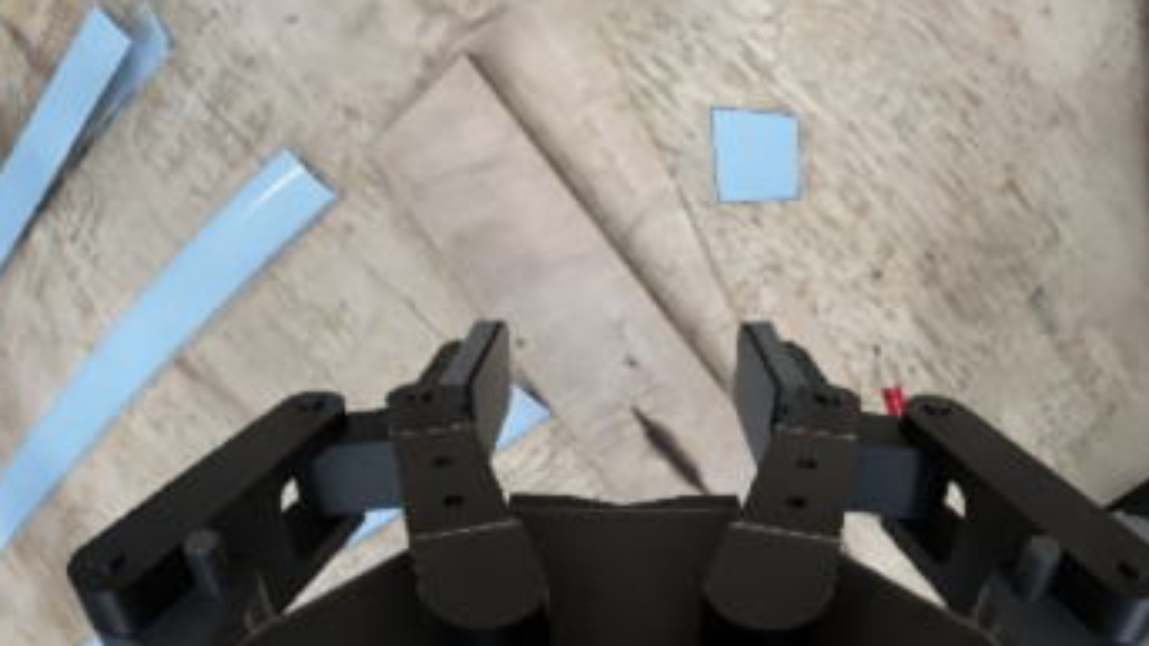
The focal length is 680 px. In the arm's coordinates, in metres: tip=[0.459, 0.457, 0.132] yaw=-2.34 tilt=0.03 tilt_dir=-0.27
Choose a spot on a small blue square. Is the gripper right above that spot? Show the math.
Small blue square: at (752, 169)
Where the gripper would land: (627, 237)
Gap right in the image ≈ 0.053 m
Gap up in the image ≈ 0.030 m
Image right, in the arm's axes = (cos(yaw), sin(yaw)) = (cos(-2.34), sin(-2.34)) = (-0.696, -0.718)
Image up, in the arm's axes = (-sin(yaw), cos(yaw)) = (0.718, -0.696)
Move = gap right * image right + gap up * image up = 0.053 * (-0.696, -0.718) + 0.030 * (0.718, -0.696) = (-0.015, -0.059) m
Target = tip + move = (0.459, 0.457) + (-0.015, -0.059) = (0.444, 0.398) m
Length of the move = sqrt((-0.015)^2 + (-0.059)^2) = 0.061 m
Lined up (within 0.02 m)? 0.061 >= 0.02, so no
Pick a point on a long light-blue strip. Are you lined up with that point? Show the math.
Long light-blue strip: at (41, 162)
Where the gripper would land: (627, 237)
Gap right in the image ≈ -0.325 m
Gap up in the image ≈ 0.039 m
Image right, in the arm's axes = (cos(yaw), sin(yaw)) = (cos(-2.34), sin(-2.34)) = (-0.696, -0.718)
Image up, in the arm's axes = (-sin(yaw), cos(yaw)) = (0.718, -0.696)
Move = gap right * image right + gap up * image up = -0.325 * (-0.696, -0.718) + 0.039 * (0.718, -0.696) = (0.254, 0.206) m
Target = tip + move = (0.459, 0.457) + (0.254, 0.206) = (0.713, 0.663) m
Length of the move = sqrt(0.254^2 + 0.206^2) = 0.327 m
Lined up (within 0.02 m)? 0.327 >= 0.02, so no
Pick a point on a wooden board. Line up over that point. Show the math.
Wooden board: at (517, 232)
Where the gripper would land: (627, 237)
Gap right in the image ≈ -0.044 m
Gap up in the image ≈ 0.005 m
Image right, in the arm's axes = (cos(yaw), sin(yaw)) = (cos(-2.34), sin(-2.34)) = (-0.696, -0.718)
Image up, in the arm's axes = (-sin(yaw), cos(yaw)) = (0.718, -0.696)
Move = gap right * image right + gap up * image up = -0.044 * (-0.696, -0.718) + 0.005 * (0.718, -0.696) = (0.034, 0.028) m
Target = tip + move = (0.459, 0.457) + (0.034, 0.028) = (0.493, 0.485) m
Length of the move = sqrt(0.034^2 + 0.028^2) = 0.044 m
Lined up before moving (within 0.02 m)? 0.044 >= 0.02, so no
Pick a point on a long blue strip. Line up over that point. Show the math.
Long blue strip: at (85, 399)
Where the gripper would land: (627, 237)
Gap right in the image ≈ -0.325 m
Gap up in the image ≈ -0.106 m
Image right, in the arm's axes = (cos(yaw), sin(yaw)) = (cos(-2.34), sin(-2.34)) = (-0.696, -0.718)
Image up, in the arm's axes = (-sin(yaw), cos(yaw)) = (0.718, -0.696)
Move = gap right * image right + gap up * image up = -0.325 * (-0.696, -0.718) + (-0.106) * (0.718, -0.696) = (0.150, 0.307) m
Target = tip + move = (0.459, 0.457) + (0.150, 0.307) = (0.609, 0.764) m
Length of the move = sqrt(0.150^2 + 0.307^2) = 0.342 m
Lined up before moving (within 0.02 m)? 0.342 >= 0.02, so no
